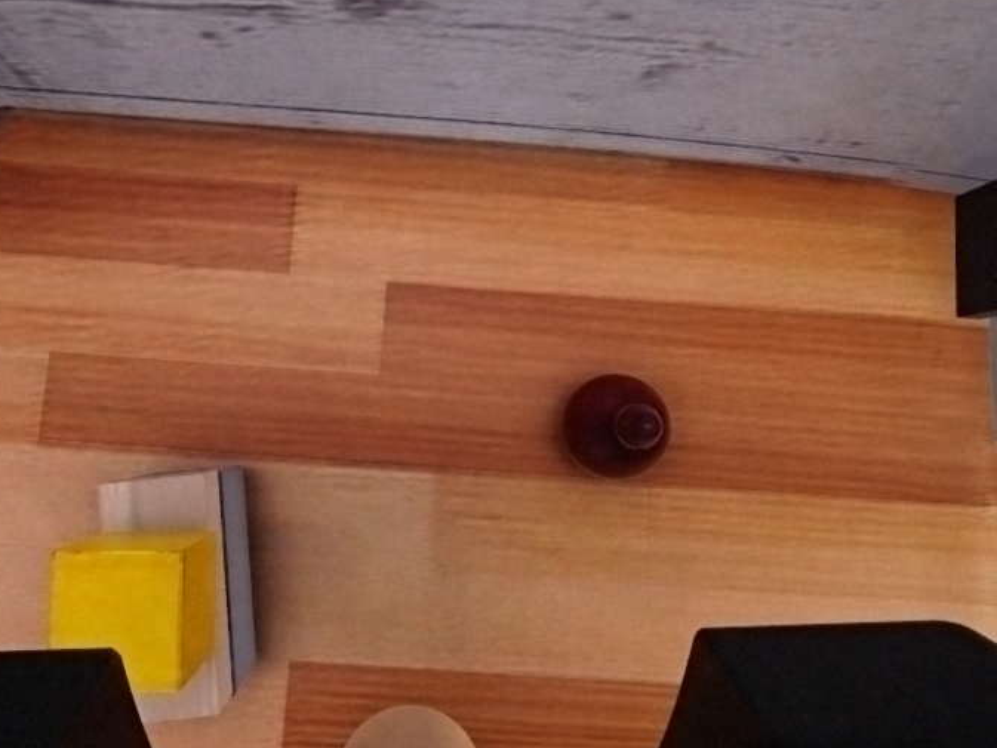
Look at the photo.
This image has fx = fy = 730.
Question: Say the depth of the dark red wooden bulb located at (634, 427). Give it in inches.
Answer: approx. 7.7 inches

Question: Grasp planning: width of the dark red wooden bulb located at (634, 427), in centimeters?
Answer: approx. 3.2 centimeters

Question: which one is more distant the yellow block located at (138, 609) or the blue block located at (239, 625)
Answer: the blue block

